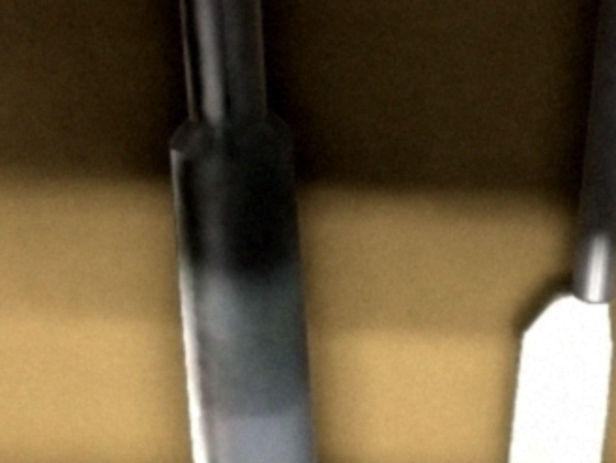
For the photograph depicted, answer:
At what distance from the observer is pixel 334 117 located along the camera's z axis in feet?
0.507

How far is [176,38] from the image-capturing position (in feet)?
0.501

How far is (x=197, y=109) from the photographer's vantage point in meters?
0.145

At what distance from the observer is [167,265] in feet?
0.534

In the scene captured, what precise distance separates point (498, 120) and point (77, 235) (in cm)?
4.8

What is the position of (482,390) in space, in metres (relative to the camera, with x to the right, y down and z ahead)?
(0.020, 0.018, 0.166)

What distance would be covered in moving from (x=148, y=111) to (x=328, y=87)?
2.0 cm

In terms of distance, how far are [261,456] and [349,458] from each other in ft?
0.058

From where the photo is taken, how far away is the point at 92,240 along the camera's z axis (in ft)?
0.533

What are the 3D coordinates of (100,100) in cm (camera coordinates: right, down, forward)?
(-2.2, -1.4, 15.6)

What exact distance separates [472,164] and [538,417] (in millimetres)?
30

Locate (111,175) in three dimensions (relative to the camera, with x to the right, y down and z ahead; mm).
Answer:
(-22, -6, 159)

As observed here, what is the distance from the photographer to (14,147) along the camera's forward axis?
0.522 ft

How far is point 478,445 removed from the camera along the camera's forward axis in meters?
0.169

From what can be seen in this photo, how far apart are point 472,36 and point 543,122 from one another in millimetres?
12

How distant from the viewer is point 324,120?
0.155 m

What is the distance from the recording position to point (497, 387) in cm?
16.5
